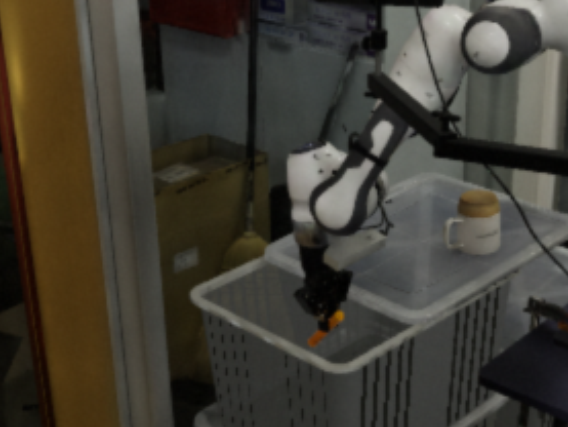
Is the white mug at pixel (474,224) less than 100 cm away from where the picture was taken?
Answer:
no
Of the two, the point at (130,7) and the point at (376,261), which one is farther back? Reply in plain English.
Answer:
The farther one is the point at (376,261).
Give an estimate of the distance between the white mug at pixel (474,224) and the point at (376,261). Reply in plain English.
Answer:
Looks like 22 cm.
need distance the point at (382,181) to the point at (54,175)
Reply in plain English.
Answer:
They're about 58 cm apart.
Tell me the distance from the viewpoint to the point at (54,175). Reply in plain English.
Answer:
197 cm from the camera.
